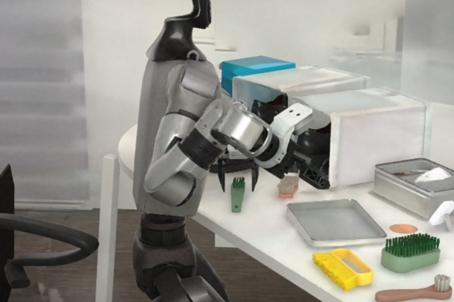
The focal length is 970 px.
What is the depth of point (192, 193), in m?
1.576
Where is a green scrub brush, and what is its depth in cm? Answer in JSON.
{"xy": [395, 259], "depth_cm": 180.8}
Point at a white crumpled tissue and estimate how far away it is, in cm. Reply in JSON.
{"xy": [436, 174], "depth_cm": 216.4}
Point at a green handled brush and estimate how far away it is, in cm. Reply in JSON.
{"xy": [238, 199], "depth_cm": 217.6}
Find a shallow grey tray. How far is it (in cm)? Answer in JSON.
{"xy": [348, 214], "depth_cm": 210.7}
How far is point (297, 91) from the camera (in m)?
2.473
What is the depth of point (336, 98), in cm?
238.5
